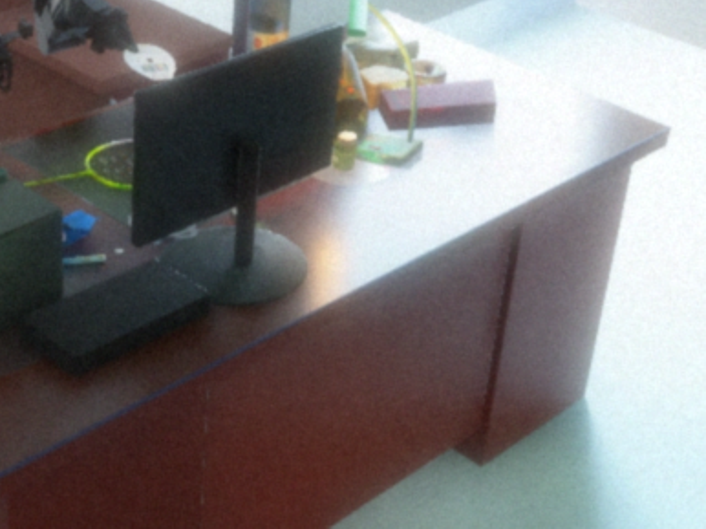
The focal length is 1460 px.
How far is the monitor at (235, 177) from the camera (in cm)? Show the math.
True span ≈ 44.6 cm
Opposite edges: (232, 305), (238, 55)
Span in the image = √((238 - 232)² + (305 - 55)²) = 250 px
Depth = focal length × true span / span in the image = 1460 × 44.6 / 250 = 260.5 cm
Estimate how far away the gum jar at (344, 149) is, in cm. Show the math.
True span ≈ 8.3 cm
Opposite edges: (344, 132), (344, 172)
Span in the image = 172 - 132 = 40 px
Depth = focal length × true span / span in the image = 1460 × 8.3 / 40 = 303.0 cm
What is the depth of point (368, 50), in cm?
336.5
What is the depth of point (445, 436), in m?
3.251
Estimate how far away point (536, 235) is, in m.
3.141
